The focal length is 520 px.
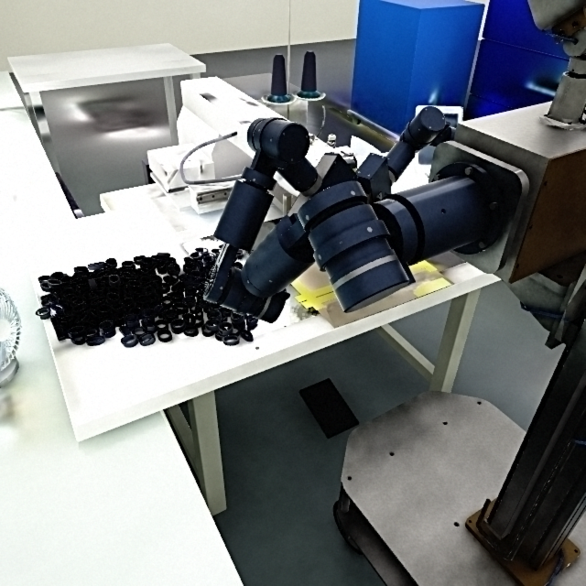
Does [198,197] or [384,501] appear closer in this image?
[384,501]

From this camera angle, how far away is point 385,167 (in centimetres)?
114.7

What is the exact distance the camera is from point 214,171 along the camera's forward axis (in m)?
1.77

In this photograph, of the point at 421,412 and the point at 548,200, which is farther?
the point at 421,412

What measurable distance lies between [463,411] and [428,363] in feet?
1.88

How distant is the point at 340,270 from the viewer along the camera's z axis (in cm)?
64.4

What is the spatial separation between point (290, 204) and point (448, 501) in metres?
0.92

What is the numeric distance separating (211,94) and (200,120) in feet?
0.34

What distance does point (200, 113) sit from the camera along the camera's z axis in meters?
1.82

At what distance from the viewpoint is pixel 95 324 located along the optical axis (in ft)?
3.86

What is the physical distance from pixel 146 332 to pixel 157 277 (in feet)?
0.73

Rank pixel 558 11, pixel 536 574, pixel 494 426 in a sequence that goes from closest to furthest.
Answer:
pixel 558 11
pixel 536 574
pixel 494 426

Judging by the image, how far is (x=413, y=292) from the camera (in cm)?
132.6

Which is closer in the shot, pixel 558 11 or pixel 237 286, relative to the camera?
pixel 558 11

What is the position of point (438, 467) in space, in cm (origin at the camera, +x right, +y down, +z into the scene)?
(37.3, 44.9, 132.6)

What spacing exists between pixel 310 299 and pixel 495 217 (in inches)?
24.89

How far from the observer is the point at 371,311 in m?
1.26

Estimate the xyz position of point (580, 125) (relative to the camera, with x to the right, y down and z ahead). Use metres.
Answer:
(0.428, -0.249, 0.768)

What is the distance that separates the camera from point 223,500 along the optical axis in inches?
63.55

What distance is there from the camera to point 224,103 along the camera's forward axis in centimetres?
170.5

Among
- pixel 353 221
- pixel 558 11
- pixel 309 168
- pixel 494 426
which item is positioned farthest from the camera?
pixel 494 426

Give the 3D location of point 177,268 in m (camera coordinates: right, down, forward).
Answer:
(-0.305, -0.064, 1.357)

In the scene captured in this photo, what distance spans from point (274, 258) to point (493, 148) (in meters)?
0.35
